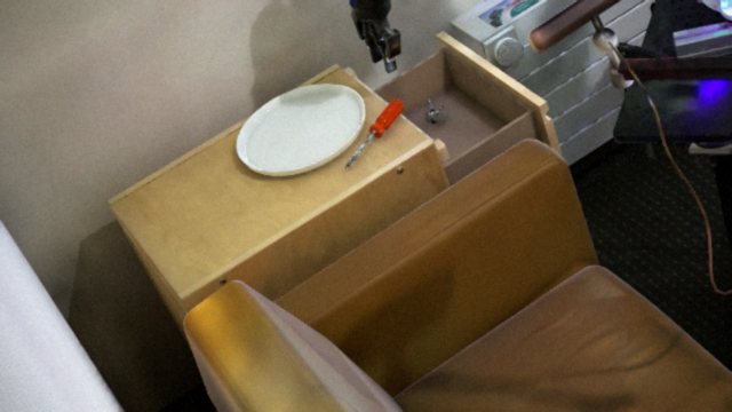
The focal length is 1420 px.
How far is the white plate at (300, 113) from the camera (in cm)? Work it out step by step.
True size ≈ 26.2 cm
Opposite edges: (241, 160), (362, 99)
Size in the image = √((362 − 241)² + (160 − 99)²) = 136 px
Depth = focal length × true size / size in the image = 1420 × 26.2 / 136 = 273.6 cm
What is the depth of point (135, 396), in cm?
316.3
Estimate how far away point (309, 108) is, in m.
2.805
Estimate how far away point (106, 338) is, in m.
3.056
